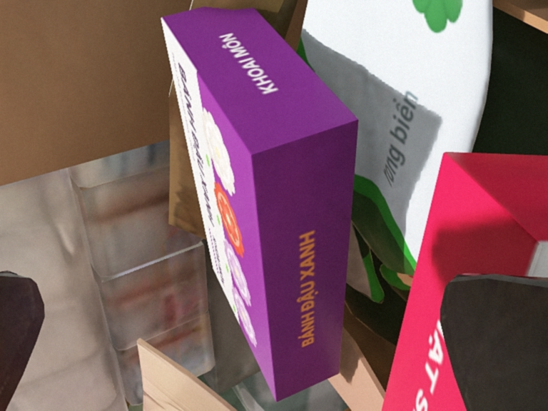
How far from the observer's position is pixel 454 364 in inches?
4.15

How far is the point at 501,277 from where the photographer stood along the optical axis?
83 millimetres

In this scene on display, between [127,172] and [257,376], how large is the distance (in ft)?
1.524

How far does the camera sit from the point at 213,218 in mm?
381

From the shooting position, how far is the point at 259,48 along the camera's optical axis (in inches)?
11.22

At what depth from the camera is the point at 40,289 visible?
52.9 cm

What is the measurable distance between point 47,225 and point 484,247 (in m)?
0.448

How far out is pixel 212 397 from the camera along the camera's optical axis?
0.441m

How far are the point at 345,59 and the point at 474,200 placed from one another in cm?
17.3

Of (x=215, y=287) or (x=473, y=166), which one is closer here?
(x=473, y=166)

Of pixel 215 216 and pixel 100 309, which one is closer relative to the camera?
pixel 215 216

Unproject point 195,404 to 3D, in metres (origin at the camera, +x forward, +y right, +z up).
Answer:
(0.473, -0.067, -0.170)

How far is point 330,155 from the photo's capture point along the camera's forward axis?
248 millimetres

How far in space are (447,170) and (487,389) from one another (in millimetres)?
78

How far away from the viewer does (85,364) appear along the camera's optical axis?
2.007 ft

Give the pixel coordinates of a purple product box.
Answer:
[230,68]

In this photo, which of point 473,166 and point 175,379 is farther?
point 175,379

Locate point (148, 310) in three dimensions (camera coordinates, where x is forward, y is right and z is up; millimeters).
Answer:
(656, -148, -125)
